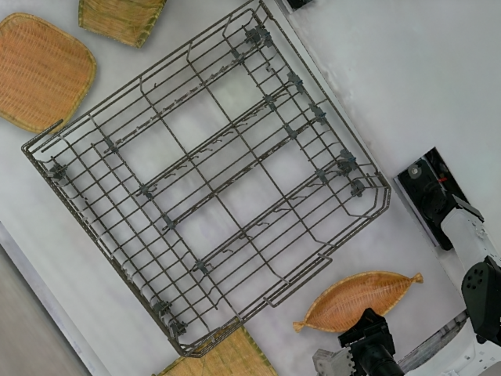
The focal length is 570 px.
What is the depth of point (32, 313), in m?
1.072
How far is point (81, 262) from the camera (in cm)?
112.5
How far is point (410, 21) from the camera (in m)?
1.247
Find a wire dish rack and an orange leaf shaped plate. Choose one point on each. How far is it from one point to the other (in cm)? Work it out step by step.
Wire dish rack: at (58, 175), depth: about 108.4 cm
Orange leaf shaped plate: at (321, 314), depth: about 118.8 cm
Difference across the image: about 58.7 cm
Depth difference = 118.8 - 108.4 = 10.4 cm
Distance = sqrt(difference across the image^2 + depth difference^2) = sqrt(58.7^2 + 10.4^2) = 59.6 cm
